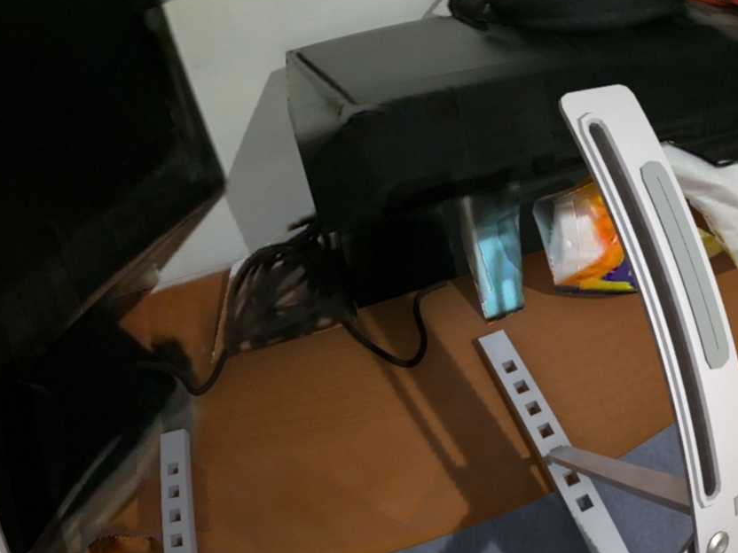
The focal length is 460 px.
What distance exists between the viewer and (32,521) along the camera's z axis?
0.173 metres

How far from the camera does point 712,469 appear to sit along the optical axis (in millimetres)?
74

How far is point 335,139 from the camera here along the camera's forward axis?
155 millimetres

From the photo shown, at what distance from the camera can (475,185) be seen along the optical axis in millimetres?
184

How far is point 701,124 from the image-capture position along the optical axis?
193 mm

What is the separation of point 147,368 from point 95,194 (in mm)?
107

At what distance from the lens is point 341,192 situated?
17.0cm

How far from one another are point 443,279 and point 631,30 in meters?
0.172

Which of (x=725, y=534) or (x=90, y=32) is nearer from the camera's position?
(x=725, y=534)

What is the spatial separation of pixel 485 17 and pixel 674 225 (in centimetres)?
15.7

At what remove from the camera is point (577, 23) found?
168 millimetres

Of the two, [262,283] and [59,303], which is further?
[262,283]

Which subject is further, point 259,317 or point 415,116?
point 259,317

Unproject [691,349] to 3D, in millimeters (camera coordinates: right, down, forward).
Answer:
(67, 15, 78)

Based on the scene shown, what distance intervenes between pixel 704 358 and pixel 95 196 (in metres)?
0.258

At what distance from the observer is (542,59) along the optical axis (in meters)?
0.152

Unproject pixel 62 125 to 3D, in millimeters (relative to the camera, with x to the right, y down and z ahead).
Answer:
(-149, -74, 178)
